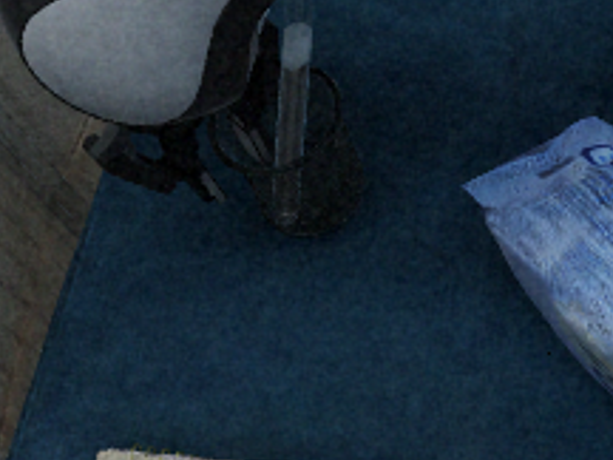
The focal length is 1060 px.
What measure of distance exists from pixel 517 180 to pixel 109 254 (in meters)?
0.327

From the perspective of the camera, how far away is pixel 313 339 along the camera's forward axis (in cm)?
72.6

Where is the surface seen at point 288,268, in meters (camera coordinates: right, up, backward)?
(-0.012, -0.028, -0.761)

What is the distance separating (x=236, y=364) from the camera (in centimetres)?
73.3

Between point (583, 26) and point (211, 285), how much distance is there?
34.2cm

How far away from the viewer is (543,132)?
0.758 meters

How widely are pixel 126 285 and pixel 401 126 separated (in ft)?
0.768

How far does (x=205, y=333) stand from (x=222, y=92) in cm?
36.2

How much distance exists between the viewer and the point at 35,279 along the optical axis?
45.34 inches

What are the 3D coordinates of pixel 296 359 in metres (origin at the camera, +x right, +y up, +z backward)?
(-0.006, -0.088, -0.722)

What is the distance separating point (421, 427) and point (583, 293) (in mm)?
155

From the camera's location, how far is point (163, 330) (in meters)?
0.764

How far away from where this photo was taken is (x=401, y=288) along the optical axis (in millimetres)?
727

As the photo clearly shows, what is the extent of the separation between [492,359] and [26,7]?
39.7 cm

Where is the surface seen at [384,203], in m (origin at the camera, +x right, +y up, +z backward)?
(0.057, 0.020, -0.766)

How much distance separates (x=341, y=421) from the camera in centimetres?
68.9

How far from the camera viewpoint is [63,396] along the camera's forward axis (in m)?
0.760

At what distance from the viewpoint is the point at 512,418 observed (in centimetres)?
65.6
